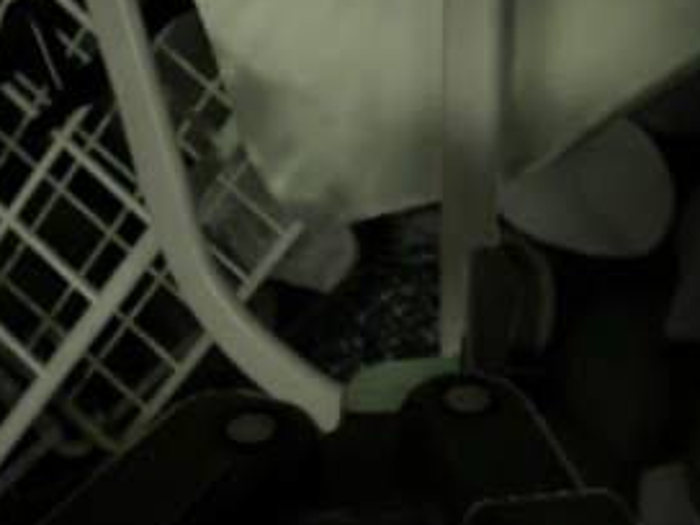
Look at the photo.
Going 60 centimetres along the direction the fingers point: short of the white wire rack at <165, 392> still? Return a boolean.
=> false
Robot hand: nearer to point <348, 217> or to the black clothes hanger at <34, 16>?
=> point <348, 217>
Compute the lateral displacement of the white wire rack at <165, 392> from the center of the fingertips. A rough figure will do. Say it as you would aloud.
=> fourteen centimetres left
how much sideways and how much vertical for the gripper to target point <263, 63>
A rough figure will do. Say it as you would aloud.
=> six centimetres left, zero centimetres up
tcp to point <263, 63> along the approach axis, how far
A rough figure will do. Say it as you would aloud.
=> eleven centimetres
To aim straight at the white wire rack at <165, 392>, how far up or down in the end effector's frame should the gripper travel? A rough figure will do. Say it as you would aloud.
=> twenty centimetres down
